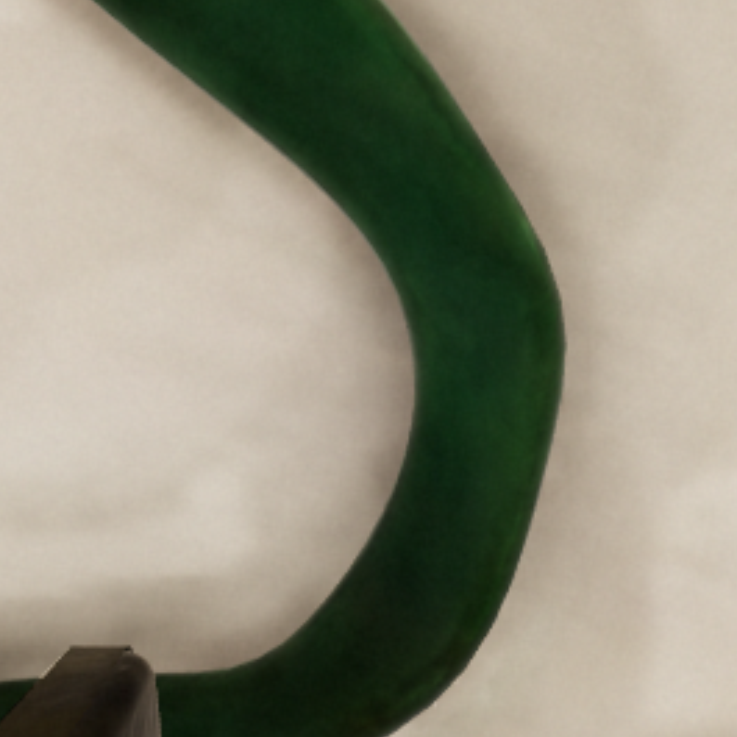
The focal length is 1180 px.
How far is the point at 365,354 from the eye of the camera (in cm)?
13.1

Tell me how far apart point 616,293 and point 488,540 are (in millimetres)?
30

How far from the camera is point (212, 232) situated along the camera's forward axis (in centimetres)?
12.1

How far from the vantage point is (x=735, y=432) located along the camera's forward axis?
12.7cm

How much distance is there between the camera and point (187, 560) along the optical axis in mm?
141

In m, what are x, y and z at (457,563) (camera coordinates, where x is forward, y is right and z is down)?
(0.116, 0.009, 0.019)

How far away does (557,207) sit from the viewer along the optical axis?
0.385ft

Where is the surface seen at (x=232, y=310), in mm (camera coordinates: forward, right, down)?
(127, -14, -6)

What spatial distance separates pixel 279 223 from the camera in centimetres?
12.1

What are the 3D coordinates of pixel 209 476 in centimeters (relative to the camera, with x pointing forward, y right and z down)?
(13.7, -1.8, 1.2)

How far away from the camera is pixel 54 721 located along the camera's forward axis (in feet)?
0.245

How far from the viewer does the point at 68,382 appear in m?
0.130

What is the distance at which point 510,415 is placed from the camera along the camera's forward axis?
0.358ft

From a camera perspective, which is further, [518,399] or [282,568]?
[282,568]

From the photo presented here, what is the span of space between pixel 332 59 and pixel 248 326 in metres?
0.044

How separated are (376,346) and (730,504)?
0.043 m

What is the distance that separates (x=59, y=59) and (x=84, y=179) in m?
0.013

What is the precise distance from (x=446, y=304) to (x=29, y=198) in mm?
44

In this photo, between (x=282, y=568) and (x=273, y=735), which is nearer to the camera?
(x=273, y=735)

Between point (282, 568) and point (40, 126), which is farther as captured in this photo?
point (282, 568)

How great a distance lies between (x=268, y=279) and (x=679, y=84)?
0.153 ft
